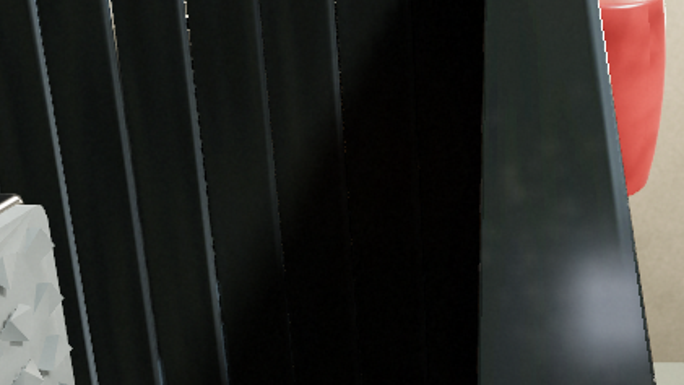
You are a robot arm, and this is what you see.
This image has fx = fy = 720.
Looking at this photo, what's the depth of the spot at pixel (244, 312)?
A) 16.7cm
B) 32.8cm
A
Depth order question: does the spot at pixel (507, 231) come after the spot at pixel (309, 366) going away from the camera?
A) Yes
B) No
B
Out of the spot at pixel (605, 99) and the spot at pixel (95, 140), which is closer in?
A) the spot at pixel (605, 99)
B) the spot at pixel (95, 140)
A
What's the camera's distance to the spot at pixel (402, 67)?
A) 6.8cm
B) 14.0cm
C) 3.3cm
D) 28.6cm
B
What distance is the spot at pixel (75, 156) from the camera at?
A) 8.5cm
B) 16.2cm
B
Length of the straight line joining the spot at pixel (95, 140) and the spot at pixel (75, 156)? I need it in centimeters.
0.6cm.
